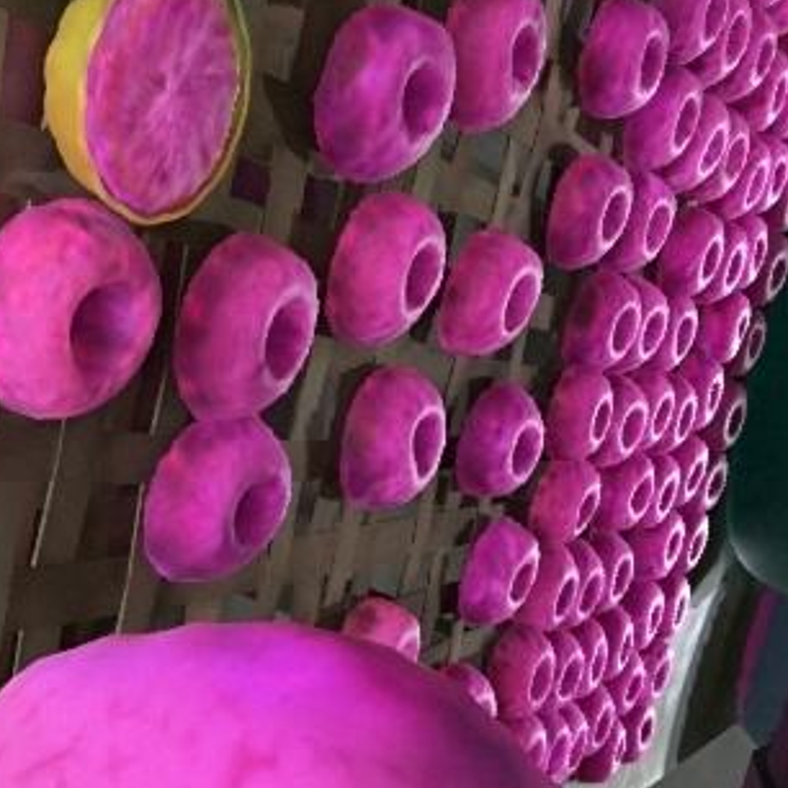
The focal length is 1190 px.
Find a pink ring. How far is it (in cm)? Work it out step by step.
Pixel: (390, 292)
Edge pixels: (361, 344), (410, 198)
Span in pixels = √((410 − 361)² + (344 − 198)²) = 154 px
Actual span ≈ 5.4 cm
Distance = focal length × actual span / span in pixels = 1190 × 5.4 / 154 = 41.7 cm
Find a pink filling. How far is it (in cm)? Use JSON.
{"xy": [181, 75], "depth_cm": 29.6}
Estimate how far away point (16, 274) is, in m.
0.283
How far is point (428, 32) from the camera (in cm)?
38.4
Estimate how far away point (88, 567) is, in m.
0.362
